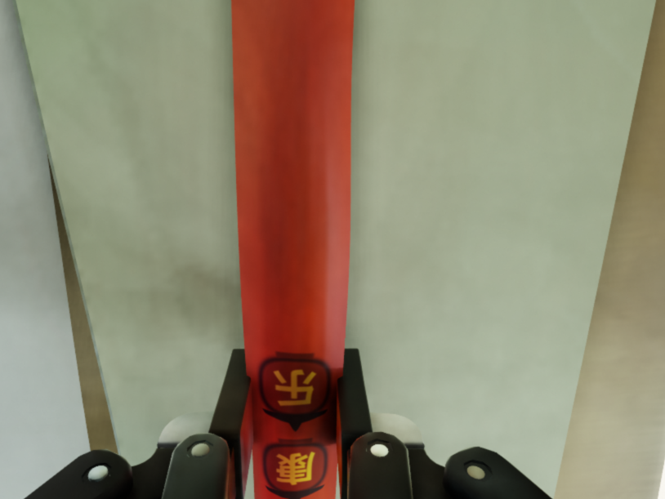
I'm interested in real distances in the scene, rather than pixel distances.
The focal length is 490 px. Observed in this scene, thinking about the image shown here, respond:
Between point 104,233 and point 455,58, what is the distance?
111 mm

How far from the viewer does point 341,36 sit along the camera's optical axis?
10.1cm

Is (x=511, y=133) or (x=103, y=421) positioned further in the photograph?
(x=103, y=421)

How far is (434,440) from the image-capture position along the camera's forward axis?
0.561 ft

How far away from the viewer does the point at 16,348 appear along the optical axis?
0.519 feet

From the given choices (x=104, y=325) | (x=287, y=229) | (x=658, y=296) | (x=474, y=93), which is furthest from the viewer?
(x=658, y=296)

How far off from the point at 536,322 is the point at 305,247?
0.085 meters

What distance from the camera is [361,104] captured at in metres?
0.133

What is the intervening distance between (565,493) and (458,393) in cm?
10.7

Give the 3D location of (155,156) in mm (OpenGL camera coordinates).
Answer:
(-50, 26, -137)

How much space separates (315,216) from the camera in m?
0.110

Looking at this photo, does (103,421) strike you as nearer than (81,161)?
No

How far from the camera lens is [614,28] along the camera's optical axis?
128 mm

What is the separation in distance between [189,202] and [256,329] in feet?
0.148

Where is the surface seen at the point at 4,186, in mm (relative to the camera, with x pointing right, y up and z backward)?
(-97, 19, -141)

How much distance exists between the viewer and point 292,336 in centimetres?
12.0

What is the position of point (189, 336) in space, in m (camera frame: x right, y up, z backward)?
(-0.046, -0.028, -0.157)

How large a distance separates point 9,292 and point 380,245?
0.388 ft

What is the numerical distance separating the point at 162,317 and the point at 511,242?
110 millimetres

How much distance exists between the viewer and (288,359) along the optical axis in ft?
0.401

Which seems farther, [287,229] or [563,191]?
[563,191]

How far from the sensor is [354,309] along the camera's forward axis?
0.505 ft

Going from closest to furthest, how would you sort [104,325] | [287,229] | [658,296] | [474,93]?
[287,229] → [474,93] → [104,325] → [658,296]
